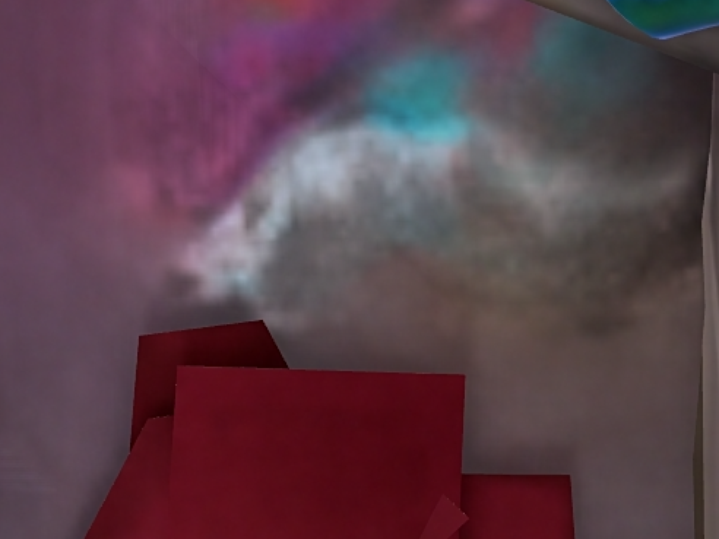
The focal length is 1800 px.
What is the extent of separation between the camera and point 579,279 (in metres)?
0.17

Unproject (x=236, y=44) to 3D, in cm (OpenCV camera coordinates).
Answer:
(-1.2, -2.1, 17.0)

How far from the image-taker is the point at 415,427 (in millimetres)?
172

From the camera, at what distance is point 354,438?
171mm

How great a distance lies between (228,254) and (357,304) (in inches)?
0.53

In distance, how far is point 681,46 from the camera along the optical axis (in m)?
0.12

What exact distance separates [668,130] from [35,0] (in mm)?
62

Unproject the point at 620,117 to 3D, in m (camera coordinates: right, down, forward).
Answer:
(0.025, -0.015, 0.174)

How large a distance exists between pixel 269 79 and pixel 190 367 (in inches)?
1.12

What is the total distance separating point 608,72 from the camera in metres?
0.17

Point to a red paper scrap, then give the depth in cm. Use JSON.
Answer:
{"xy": [135, 525], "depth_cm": 17.0}

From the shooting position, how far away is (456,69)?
17.5 cm

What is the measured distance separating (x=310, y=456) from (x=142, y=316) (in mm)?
21

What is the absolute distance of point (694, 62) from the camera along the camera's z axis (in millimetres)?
122

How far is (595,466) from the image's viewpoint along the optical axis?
0.601 ft
